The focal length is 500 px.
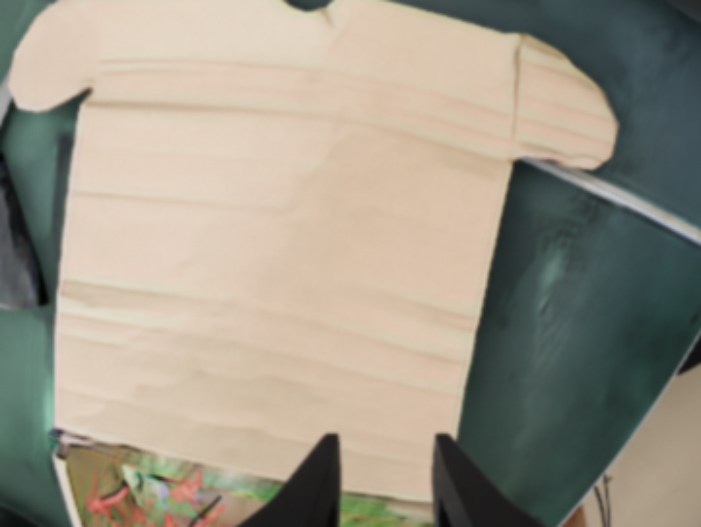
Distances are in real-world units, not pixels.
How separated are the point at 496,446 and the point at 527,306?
0.078 metres

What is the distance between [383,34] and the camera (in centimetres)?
15.7

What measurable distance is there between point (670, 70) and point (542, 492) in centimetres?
22.1

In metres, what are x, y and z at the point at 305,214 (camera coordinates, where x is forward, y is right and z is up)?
(0.165, -0.015, 0.016)

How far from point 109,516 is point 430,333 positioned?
18.0 cm

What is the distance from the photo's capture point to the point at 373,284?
0.553 feet

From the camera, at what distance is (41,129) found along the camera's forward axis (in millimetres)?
180

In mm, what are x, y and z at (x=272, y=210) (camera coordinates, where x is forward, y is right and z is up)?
(165, -26, 17)

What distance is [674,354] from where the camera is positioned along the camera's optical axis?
0.680 ft

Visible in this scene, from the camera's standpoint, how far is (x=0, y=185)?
18.4 cm

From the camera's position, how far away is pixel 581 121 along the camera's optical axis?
6.43 inches

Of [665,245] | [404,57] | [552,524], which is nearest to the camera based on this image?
[404,57]

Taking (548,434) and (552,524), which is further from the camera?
(552,524)

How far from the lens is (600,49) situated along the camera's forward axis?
160 mm

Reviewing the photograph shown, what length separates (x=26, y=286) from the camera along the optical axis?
7.89 inches

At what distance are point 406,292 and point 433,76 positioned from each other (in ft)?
0.245
